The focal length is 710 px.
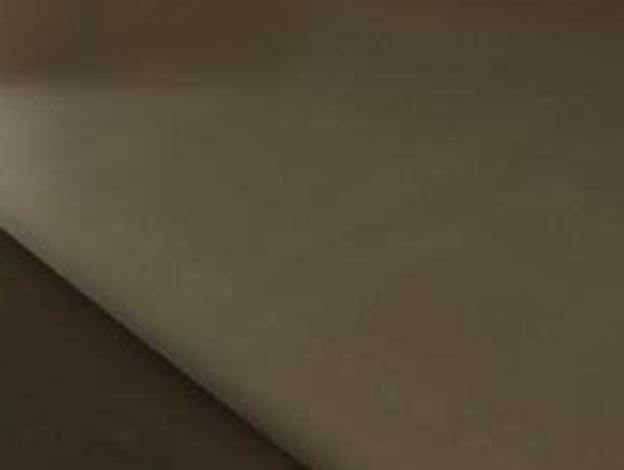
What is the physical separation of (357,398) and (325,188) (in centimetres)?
2.5

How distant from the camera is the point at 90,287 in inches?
4.97

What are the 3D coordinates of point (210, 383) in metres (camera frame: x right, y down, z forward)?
(-0.015, 0.022, 0.105)

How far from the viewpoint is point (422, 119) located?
7.3cm

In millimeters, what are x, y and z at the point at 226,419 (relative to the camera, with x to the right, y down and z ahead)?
(-12, 26, 100)

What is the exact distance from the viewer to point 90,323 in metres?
0.12

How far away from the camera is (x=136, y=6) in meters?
0.10

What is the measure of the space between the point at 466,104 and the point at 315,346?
0.04m

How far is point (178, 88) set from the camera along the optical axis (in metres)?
0.10

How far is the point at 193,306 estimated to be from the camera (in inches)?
4.14

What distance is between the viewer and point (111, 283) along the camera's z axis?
12.1 cm

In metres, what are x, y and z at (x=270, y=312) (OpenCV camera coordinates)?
(-0.005, 0.010, 0.094)

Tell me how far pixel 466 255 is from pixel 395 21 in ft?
0.08

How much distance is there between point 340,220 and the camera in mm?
83

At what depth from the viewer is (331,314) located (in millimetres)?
86

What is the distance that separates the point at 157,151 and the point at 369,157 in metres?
0.04

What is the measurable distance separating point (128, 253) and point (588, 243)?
0.252ft
